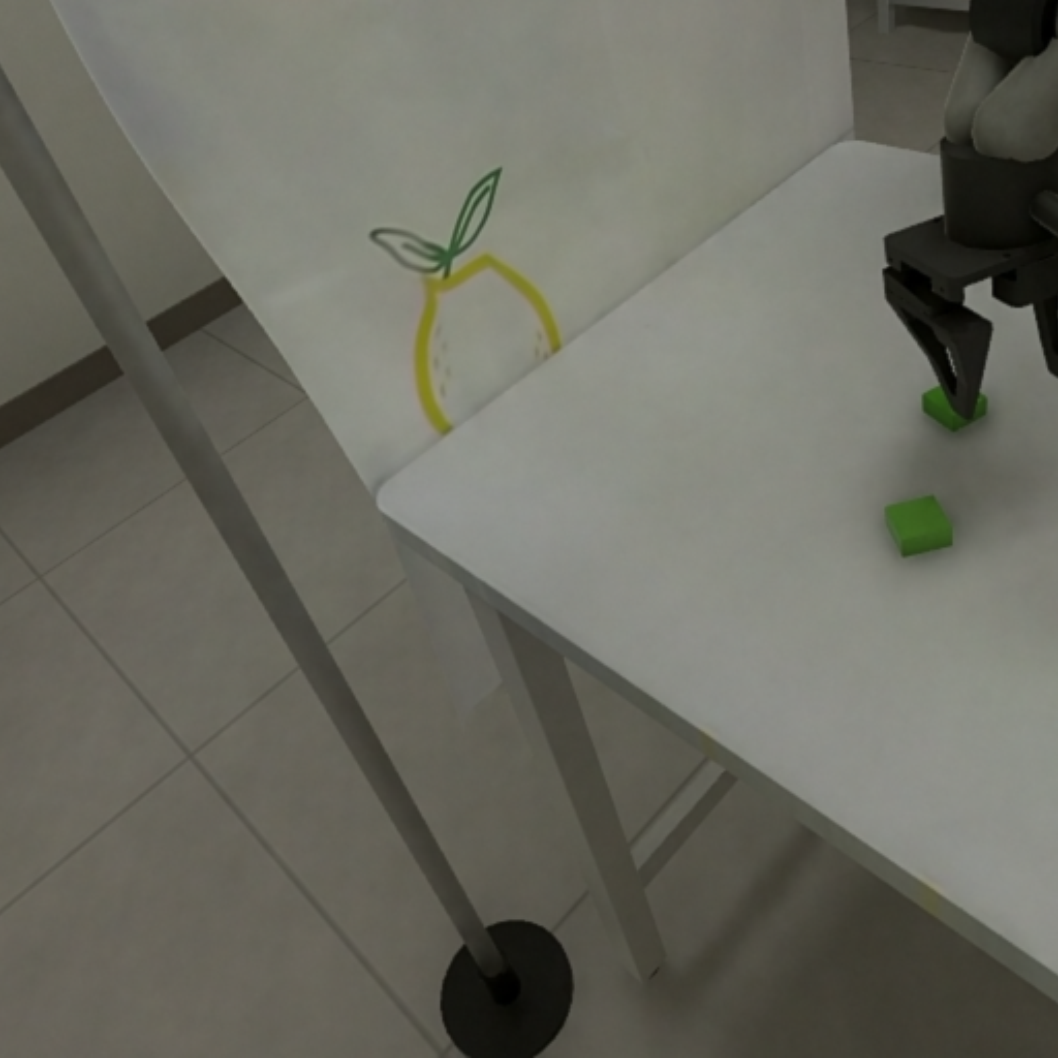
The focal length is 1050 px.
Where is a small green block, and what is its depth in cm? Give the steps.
Pixel: (918, 521)
Endpoints: (889, 533), (948, 519)
Size in pixels = √((948 - 889)² + (533 - 519)²) = 61 px
Actual size ≈ 3.3 cm
Distance from the camera = focal length × actual size / size in pixels = 1050 × 3.3 / 61 = 56.8 cm
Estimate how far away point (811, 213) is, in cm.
90.6
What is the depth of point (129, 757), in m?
1.539
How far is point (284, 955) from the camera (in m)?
1.257
